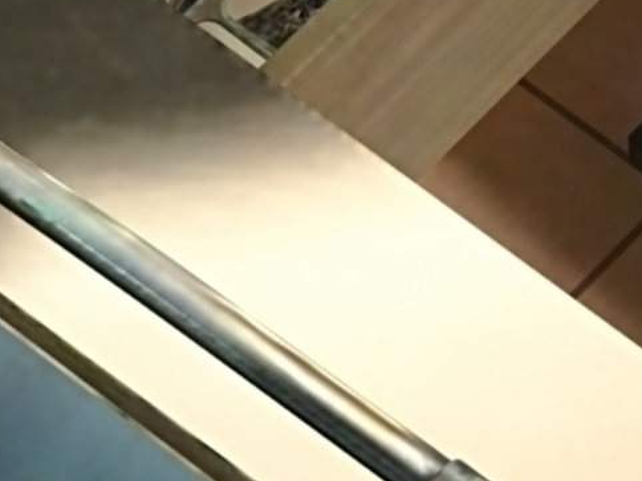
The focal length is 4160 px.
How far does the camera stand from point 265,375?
1.09m

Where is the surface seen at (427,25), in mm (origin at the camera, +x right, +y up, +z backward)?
(40, 81, -1565)

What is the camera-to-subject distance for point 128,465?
1.06 metres

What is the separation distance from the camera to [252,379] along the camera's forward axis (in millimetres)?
1091

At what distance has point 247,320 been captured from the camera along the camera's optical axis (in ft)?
3.59

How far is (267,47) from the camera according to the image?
1601 millimetres

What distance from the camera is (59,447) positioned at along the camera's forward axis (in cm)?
106.6

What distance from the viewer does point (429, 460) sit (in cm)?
106.8

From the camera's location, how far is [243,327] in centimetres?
109.2

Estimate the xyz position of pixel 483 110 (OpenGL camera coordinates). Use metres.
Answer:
(0.065, 0.052, -1.659)

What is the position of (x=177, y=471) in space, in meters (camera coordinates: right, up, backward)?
(-0.037, -0.059, -1.061)

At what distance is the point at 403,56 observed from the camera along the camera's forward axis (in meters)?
1.56
